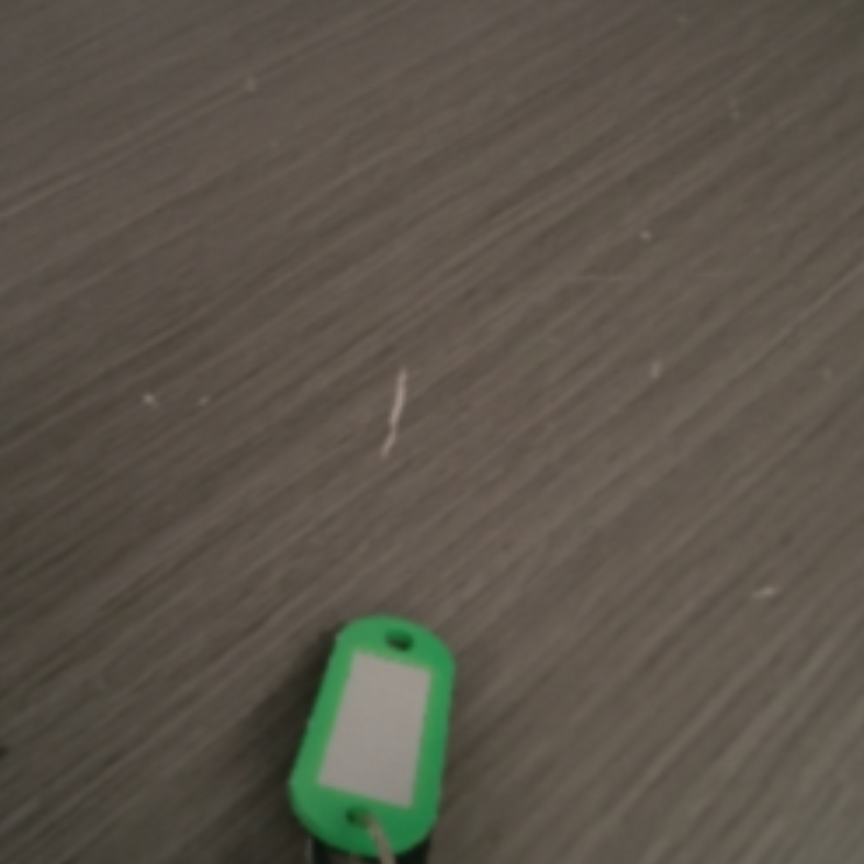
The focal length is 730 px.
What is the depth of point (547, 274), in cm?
18.3
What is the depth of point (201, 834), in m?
0.13
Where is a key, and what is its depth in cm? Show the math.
Location: (369, 722)
Edge pixels: (297, 755), (440, 779)
Apparent size = √((440 - 297)² + (779 - 755)²) = 145 px
Real size ≈ 2.2 cm
Depth = focal length × real size / apparent size = 730 × 2.2 / 145 = 11.1 cm
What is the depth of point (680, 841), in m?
0.13
